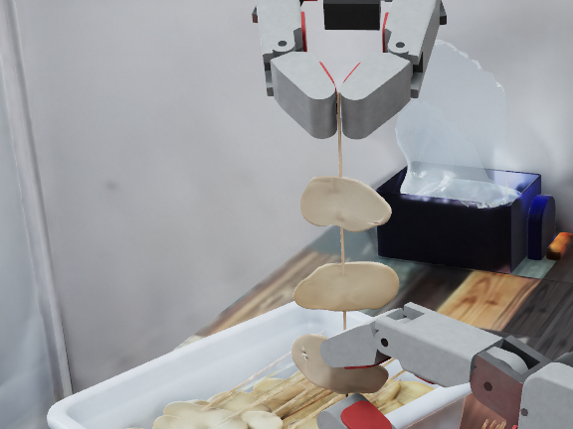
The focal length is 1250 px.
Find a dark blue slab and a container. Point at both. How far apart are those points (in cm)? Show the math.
Dark blue slab: at (542, 216), depth ≈ 152.0 cm
Container: at (429, 197), depth ≈ 150.6 cm
Gap across the image ≈ 14.1 cm
Depth gap = 152.0 - 150.6 = 1.4 cm
Straight-line distance = √(gap across the image² + depth gap²) = √(14.1² + 1.4²) = 14.2 cm
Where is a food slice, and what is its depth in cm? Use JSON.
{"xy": [334, 198], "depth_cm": 81.4}
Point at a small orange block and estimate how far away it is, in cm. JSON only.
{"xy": [557, 244], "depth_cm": 154.5}
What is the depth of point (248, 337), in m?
1.191
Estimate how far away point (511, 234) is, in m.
1.484
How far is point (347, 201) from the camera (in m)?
0.810
